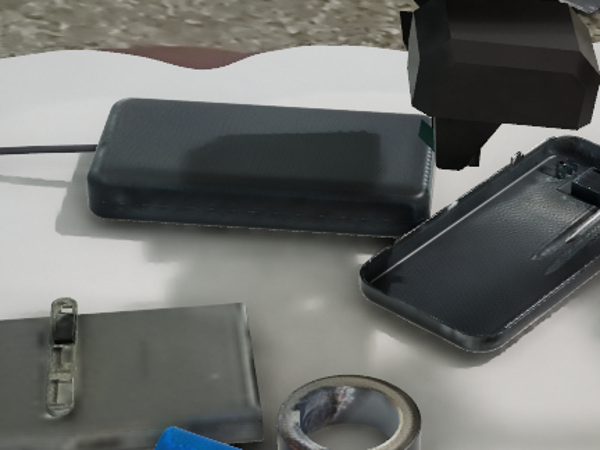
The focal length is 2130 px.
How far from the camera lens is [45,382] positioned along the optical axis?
77.3cm

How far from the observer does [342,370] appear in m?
0.799

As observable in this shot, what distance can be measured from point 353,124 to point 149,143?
0.087 m

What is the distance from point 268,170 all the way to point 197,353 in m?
0.113

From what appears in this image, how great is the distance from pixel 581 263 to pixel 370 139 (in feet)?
0.345

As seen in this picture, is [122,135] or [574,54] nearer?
[574,54]

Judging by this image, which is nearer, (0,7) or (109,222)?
(109,222)

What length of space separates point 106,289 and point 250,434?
0.373 feet

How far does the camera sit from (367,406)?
767 millimetres

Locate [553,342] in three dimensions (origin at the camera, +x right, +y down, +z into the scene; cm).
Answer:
(9.7, 4.5, 81.2)

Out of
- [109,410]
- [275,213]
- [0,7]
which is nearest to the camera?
[109,410]

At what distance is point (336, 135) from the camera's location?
89.3 cm

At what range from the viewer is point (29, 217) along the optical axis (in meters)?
0.883

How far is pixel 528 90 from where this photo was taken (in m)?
0.711

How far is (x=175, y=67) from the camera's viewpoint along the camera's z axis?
38.67 inches

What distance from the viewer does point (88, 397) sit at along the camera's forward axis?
76.6 cm

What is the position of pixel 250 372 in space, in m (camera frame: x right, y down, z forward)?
(-0.018, 0.054, 0.777)

